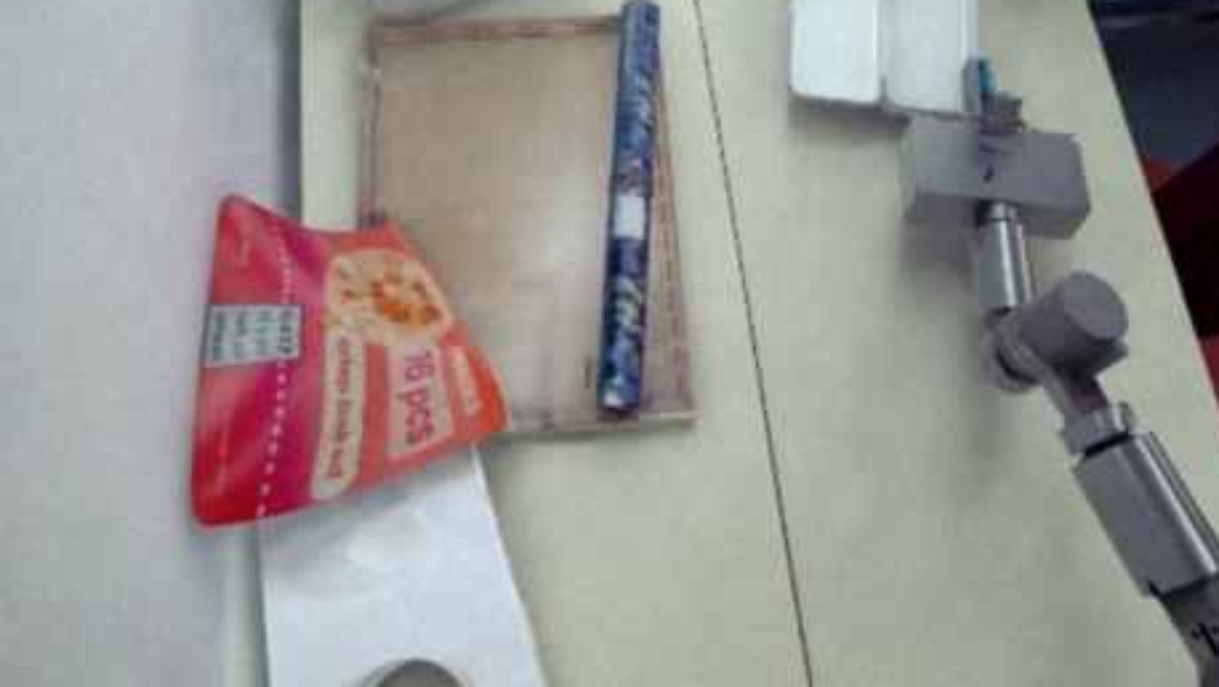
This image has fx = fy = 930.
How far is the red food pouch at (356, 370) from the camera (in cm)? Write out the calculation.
True size: about 20.5 cm
Opposite edges: (199, 359), (494, 380)
Apparent size = sqrt((494 - 199)^2 + (380 - 359)^2) = 296 px
Distance from the camera = focal length * true size / apparent size = 930 * 20.5 / 296 = 64.4 cm
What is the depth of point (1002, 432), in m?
0.81
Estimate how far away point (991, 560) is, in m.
0.77
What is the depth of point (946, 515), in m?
0.78
